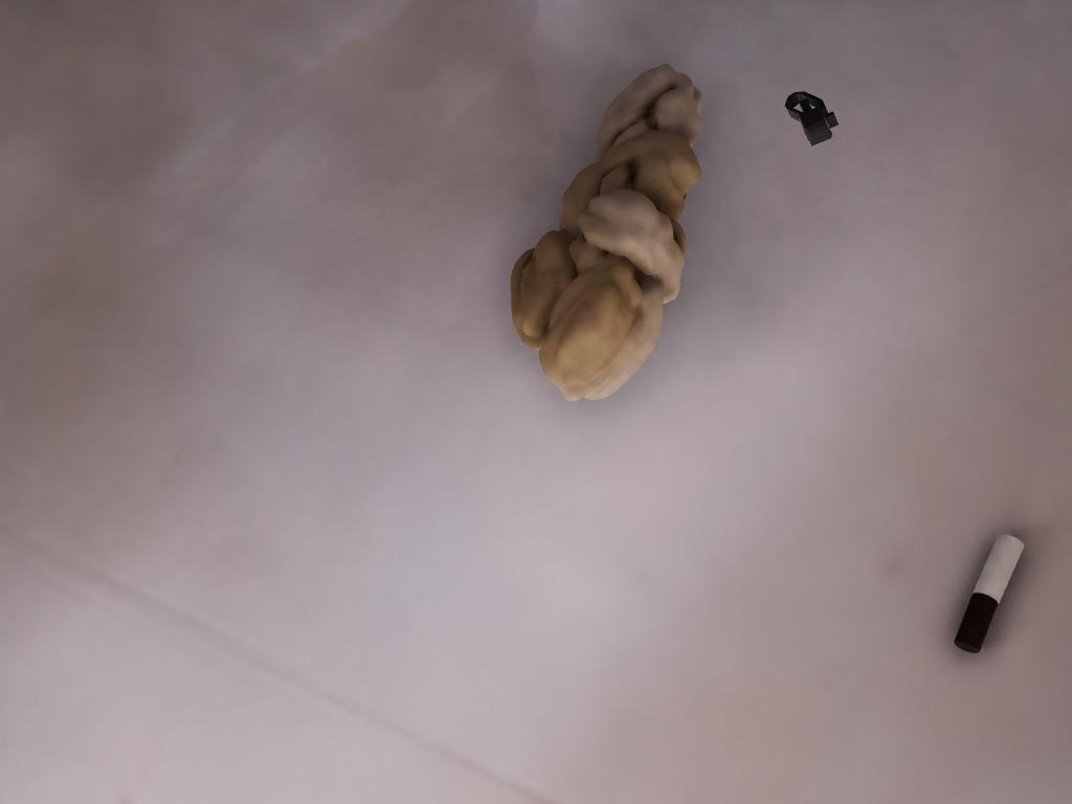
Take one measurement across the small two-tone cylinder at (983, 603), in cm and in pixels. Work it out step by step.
Actual size ≈ 4.6 cm
Endpoints: (964, 651), (1012, 536)
Size in the image = √((1012 - 964)² + (651 - 536)²) = 125 px
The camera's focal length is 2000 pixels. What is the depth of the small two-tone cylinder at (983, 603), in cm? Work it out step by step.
Distance = focal length · actual size / size in the image = 2000 · 4.6 / 125 = 73.6 cm
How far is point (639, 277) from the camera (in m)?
0.72
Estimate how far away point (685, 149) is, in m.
0.74
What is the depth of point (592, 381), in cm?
71.4
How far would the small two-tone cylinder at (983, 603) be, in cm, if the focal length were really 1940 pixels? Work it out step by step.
Distance = focal length · actual size / size in the image = 1940 · 4.6 / 125 = 71.4 cm
